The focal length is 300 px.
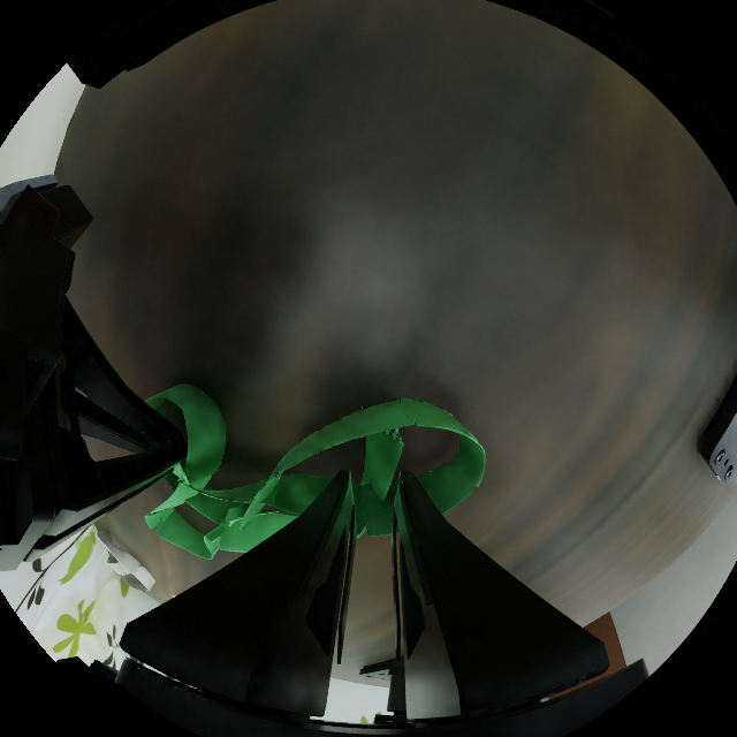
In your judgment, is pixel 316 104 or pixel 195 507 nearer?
pixel 316 104

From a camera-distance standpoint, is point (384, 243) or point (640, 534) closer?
point (384, 243)

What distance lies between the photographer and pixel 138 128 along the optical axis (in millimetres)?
75

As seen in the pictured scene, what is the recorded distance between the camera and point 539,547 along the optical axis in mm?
127

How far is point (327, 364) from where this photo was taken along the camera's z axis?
10.4cm

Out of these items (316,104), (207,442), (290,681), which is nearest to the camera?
(290,681)

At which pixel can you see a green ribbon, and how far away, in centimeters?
(448,484), 10.1 centimeters

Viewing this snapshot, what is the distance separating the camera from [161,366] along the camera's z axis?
0.116 metres

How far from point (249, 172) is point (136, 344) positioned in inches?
3.85

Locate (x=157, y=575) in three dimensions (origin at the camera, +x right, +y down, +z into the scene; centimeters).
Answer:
(-27.0, 26.4, 24.3)

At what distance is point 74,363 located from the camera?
6.1 centimetres

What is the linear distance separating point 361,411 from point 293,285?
4.8 centimetres

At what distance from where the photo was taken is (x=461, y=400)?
0.101m

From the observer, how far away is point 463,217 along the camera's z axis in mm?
80

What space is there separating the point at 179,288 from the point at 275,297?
4.6 centimetres

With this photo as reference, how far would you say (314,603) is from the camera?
0.064m

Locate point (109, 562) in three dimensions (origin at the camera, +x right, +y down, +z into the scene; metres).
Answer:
(-0.370, 0.278, 0.240)

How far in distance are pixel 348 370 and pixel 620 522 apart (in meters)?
0.184
